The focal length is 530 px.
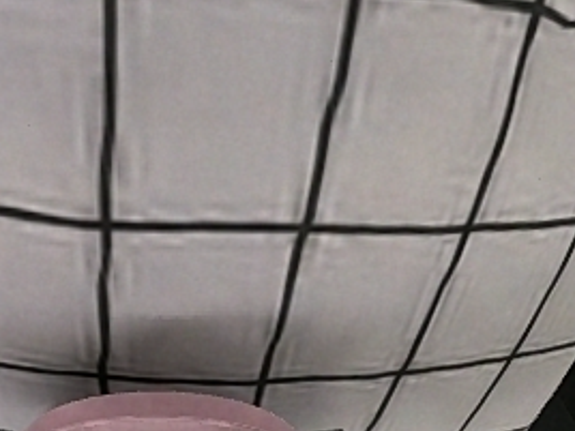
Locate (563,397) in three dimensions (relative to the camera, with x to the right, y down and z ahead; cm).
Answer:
(19.5, 13.2, 32.8)

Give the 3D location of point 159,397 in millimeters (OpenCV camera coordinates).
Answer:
(-22, 34, 93)

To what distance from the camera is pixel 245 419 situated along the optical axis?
97 millimetres

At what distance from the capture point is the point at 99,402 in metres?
0.092

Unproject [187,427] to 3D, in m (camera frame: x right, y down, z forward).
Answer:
(-0.017, 0.041, 0.095)

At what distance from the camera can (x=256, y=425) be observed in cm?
9.7

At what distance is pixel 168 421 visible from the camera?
0.091m

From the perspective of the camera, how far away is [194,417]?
0.301 feet

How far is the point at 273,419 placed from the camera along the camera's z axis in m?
0.103

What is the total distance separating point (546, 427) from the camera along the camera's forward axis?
13.34 inches

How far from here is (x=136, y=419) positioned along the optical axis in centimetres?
8.9

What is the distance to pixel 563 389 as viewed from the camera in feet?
1.099
